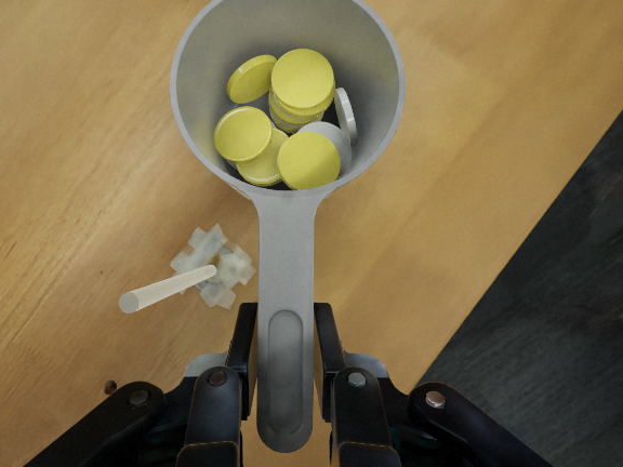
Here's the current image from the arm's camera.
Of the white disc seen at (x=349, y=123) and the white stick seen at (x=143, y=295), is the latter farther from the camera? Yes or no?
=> No
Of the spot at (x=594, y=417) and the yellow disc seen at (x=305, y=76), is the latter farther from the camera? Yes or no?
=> No
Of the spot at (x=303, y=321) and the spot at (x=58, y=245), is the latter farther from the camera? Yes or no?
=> Yes
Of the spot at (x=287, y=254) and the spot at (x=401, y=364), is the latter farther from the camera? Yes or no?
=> Yes
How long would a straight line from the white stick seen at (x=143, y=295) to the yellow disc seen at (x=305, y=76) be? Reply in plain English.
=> The distance is about 0.118 m.
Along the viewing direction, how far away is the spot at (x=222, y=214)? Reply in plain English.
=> Roughly 0.217 m.
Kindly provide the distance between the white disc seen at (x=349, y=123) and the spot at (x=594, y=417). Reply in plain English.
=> It comes to 1.255 m.
